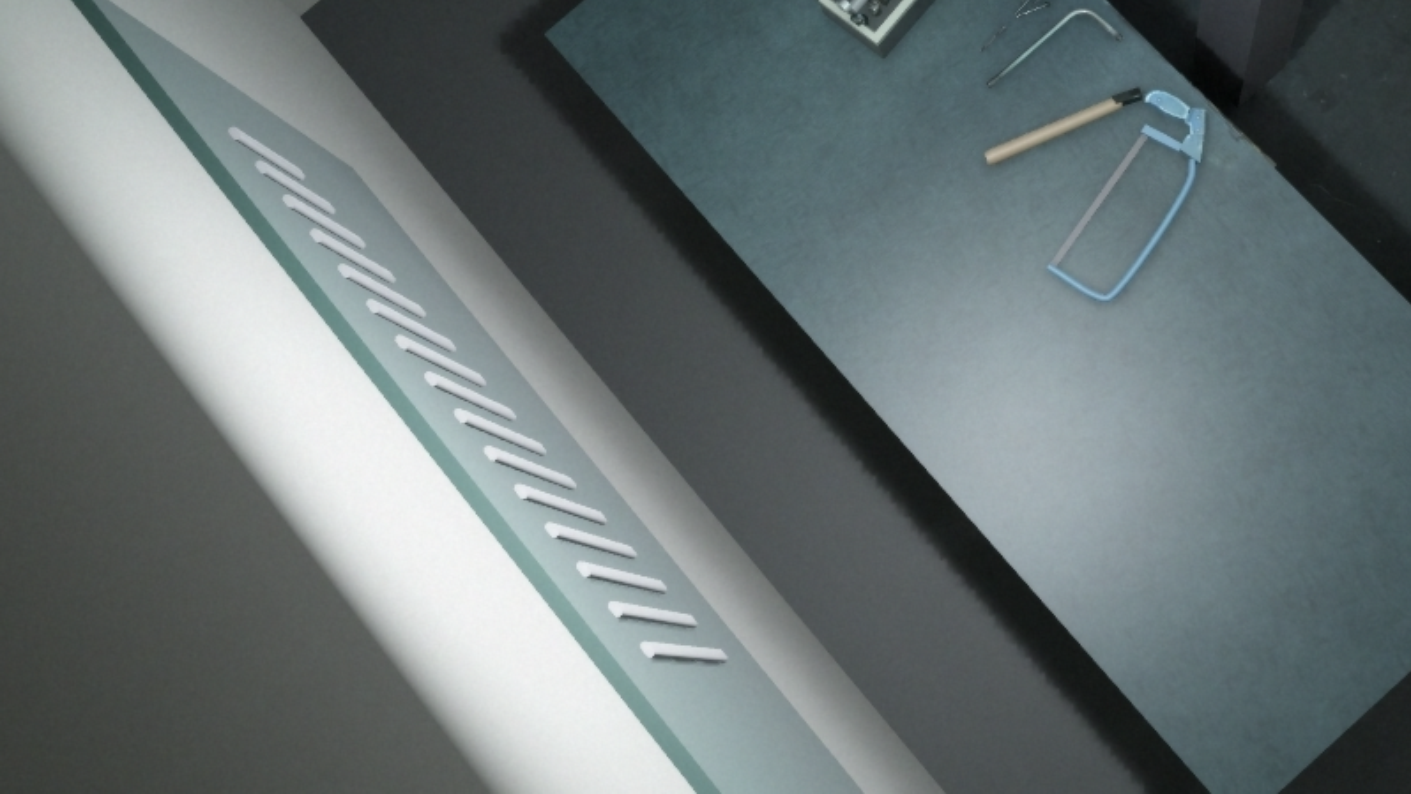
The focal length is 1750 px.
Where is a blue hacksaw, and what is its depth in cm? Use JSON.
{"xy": [1187, 145], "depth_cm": 286.0}
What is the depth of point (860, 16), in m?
2.861
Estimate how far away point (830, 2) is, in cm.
289.3
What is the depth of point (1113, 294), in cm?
282.2
